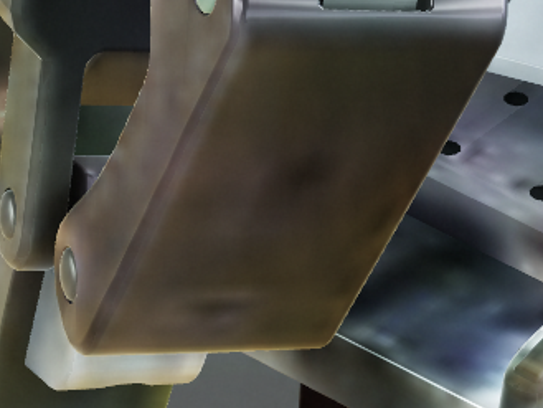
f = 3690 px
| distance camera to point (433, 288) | 31.2 inches |
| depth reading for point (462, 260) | 31.6 inches |
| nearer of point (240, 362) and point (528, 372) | point (528, 372) |
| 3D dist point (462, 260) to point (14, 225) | 16.8 inches |
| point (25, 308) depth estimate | 15.5 inches |
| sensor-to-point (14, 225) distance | 15.0 inches |
